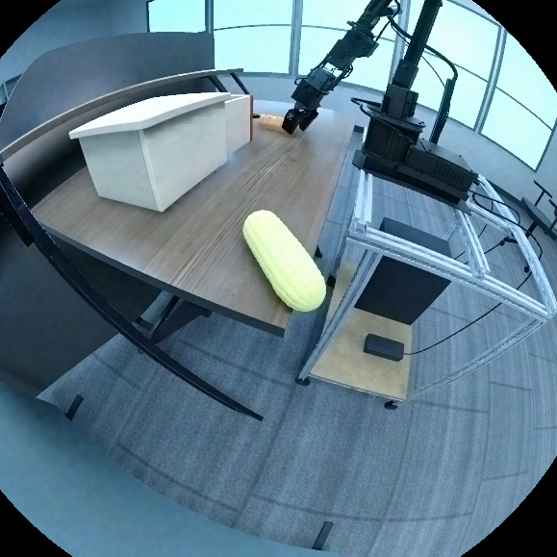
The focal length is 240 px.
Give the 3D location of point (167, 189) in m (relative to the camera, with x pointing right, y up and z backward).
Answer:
(-0.115, 0.094, -0.216)

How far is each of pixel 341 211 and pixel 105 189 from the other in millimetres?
1449

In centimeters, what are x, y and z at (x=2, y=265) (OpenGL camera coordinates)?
(-72.2, 2.8, -30.6)

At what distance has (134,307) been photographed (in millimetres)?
817

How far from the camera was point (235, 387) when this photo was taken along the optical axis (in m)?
0.779

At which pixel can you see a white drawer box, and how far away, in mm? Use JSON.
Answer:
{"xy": [170, 129], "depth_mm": 182}

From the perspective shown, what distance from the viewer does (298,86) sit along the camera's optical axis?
326 millimetres

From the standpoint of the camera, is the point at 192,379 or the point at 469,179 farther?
the point at 192,379

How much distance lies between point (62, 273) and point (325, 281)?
1.018 m

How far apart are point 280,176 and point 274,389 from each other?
72.9 centimetres

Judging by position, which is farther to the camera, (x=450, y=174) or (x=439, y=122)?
(x=439, y=122)

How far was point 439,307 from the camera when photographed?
105.5 cm

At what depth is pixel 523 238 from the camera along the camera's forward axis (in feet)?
0.970

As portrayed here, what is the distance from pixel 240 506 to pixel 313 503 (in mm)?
239

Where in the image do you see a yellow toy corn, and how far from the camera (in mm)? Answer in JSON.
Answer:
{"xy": [285, 262], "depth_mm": 151}

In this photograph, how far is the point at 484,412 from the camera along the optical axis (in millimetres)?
690

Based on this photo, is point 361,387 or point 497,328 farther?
point 497,328

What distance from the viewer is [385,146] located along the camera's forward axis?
299mm

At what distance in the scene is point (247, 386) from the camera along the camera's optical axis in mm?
785
